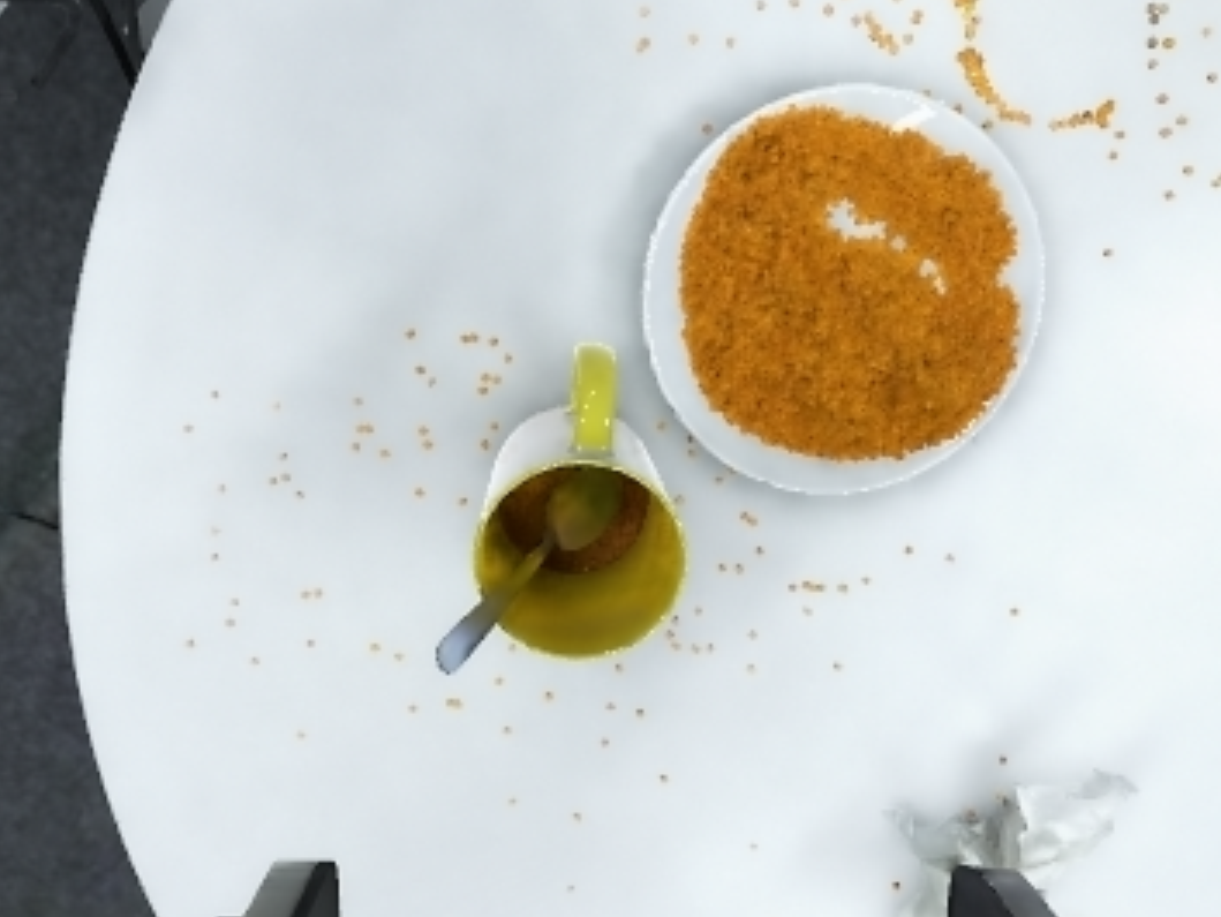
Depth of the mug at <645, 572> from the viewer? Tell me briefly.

About 0.347 m from the camera.

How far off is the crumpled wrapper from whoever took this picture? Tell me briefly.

0.423 m from the camera.

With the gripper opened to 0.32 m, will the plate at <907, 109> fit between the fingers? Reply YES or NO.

YES

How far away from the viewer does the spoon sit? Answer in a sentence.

I'd say 0.368 m.

